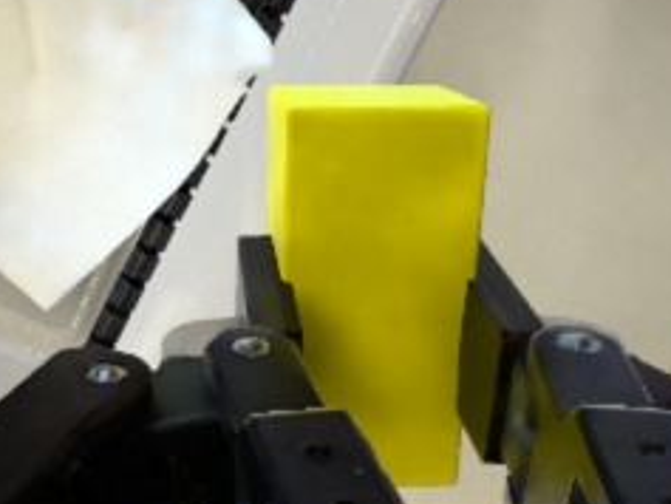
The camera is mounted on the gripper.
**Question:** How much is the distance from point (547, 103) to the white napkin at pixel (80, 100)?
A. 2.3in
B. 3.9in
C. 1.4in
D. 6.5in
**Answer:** D.

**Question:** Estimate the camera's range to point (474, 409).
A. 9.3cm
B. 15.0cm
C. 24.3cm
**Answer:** B.

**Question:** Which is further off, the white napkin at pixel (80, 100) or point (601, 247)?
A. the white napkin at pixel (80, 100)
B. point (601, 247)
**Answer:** B.

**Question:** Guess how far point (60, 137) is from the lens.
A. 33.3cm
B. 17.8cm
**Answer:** A.

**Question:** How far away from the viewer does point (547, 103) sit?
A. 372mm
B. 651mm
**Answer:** A.

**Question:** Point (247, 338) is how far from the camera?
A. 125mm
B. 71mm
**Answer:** A.

